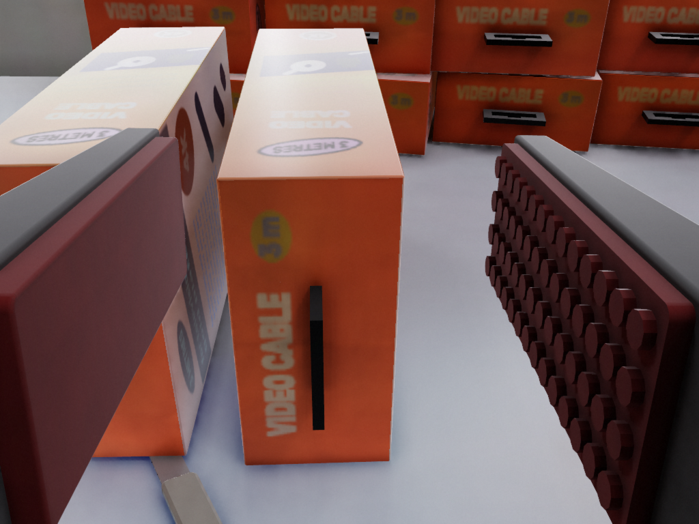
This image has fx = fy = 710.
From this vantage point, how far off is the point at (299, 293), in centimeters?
19 centimeters

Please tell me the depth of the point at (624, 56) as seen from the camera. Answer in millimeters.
427 millimeters

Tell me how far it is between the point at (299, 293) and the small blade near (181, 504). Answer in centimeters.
7 centimeters

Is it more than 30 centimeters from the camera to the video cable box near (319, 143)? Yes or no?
no

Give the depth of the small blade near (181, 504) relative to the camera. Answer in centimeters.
20 centimeters

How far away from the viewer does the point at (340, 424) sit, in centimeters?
21 centimeters

